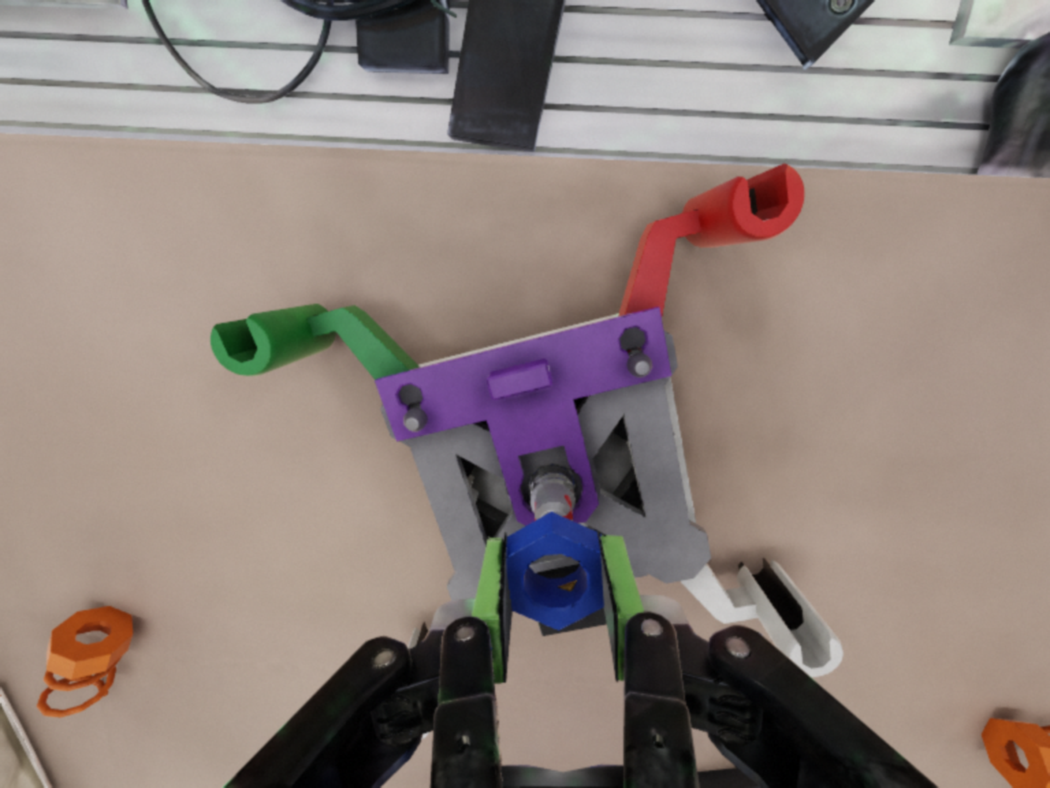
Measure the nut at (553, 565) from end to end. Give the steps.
Physical span ≈ 4.1 cm
Edges: (550, 511), (557, 630)
Span in the image = √((557 − 550)² + (630 − 511)²) = 119 px
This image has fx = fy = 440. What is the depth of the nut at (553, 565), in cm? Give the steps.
Depth = focal length × physical span ÷ span in the image = 440 × 4.1 ÷ 119 = 15.2 cm
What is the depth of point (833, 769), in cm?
7.6
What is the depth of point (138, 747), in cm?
33.1
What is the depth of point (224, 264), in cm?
22.8
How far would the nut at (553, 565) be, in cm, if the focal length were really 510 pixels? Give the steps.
Depth = focal length × physical span ÷ span in the image = 510 × 4.1 ÷ 119 = 17.6 cm
